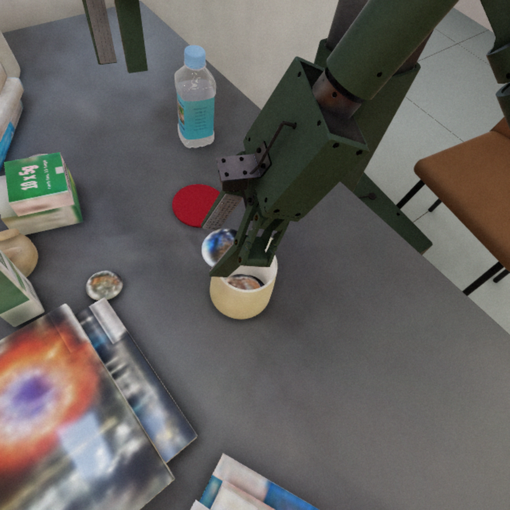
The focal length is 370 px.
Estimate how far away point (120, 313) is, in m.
0.501
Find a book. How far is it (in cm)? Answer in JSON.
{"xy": [234, 468], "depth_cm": 38.8}
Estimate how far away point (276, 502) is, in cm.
37.8
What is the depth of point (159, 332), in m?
0.495
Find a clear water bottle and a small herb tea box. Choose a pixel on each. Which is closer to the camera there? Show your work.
Clear water bottle: at (190, 114), depth: about 60.3 cm
Small herb tea box: at (51, 190), depth: about 49.8 cm
Compare the depths: 49.8 < 60.3
Closer: small herb tea box
